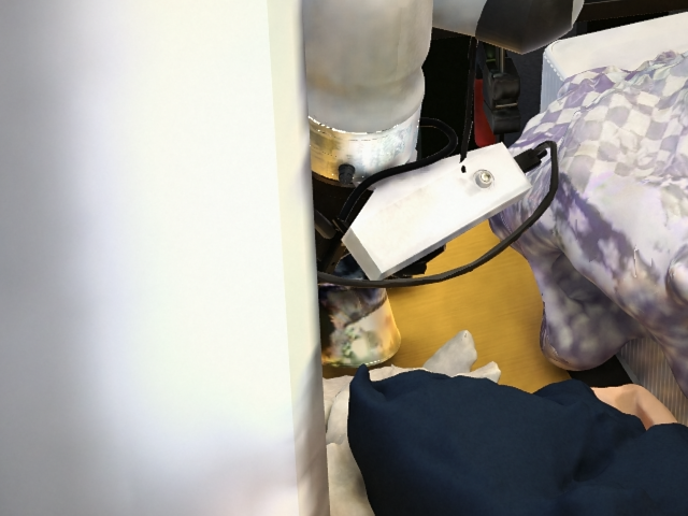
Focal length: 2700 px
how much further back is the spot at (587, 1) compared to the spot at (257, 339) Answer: Around 106.7 centimetres.
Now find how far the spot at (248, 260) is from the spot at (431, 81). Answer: Around 216.1 centimetres.
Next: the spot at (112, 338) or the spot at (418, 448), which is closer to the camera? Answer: The spot at (112, 338).
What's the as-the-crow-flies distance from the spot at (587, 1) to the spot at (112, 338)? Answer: Around 115.5 centimetres.
